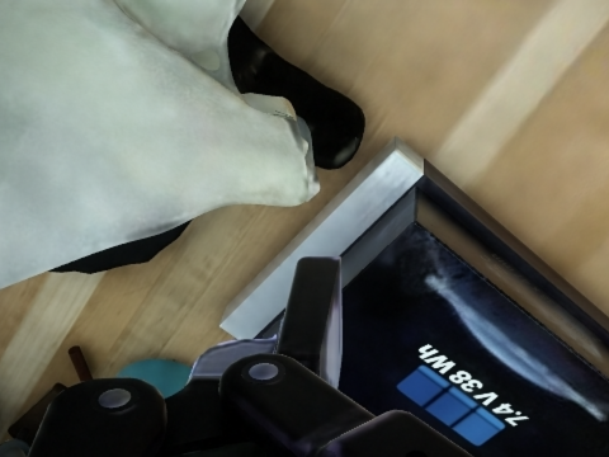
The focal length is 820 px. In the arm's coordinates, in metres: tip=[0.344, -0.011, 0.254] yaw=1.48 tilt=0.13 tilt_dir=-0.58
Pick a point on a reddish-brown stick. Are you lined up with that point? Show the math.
Reddish-brown stick: pixel (80, 359)
Where the gripper would land: above the picture
Gap right in the picture ≈ -0.225 m
Gap up in the picture ≈ -0.228 m
Picture right, in the arm's axes = (cos(yaw), sin(yaw)) = (cos(1.48), sin(1.48)) = (0.091, 0.996)
Picture up, in the arm's axes = (-sin(yaw), cos(yaw)) = (-0.996, 0.091)
Move = gap right × picture right + gap up × picture up = -0.225 × (0.091, 0.996) + (-0.228) × (-0.996, 0.091) = (0.207, -0.245) m
New position = tip + move = (0.344, -0.011) + (0.207, -0.245) = (0.551, -0.256) m
Distance to move = √(0.207² + (-0.245)²) = 0.321 m
Lined up (within 0.02 m)? 0.321 ≥ 0.02, so no
